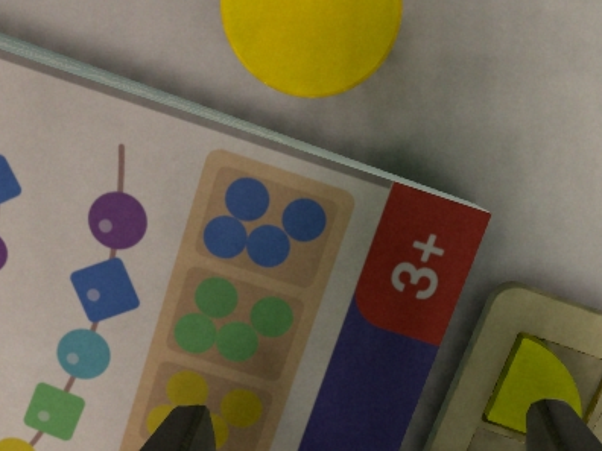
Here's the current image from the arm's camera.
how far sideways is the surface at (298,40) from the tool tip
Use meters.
That's 0.011 meters to the left.
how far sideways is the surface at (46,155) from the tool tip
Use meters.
That's 0.065 meters to the left.
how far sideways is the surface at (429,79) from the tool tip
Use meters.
That's 0.016 meters to the right.
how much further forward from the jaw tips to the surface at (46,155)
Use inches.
Estimated 2.1 inches.
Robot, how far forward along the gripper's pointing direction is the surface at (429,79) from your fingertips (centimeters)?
Approx. 8.9 centimeters.
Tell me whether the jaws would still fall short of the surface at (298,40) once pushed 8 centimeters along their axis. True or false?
false
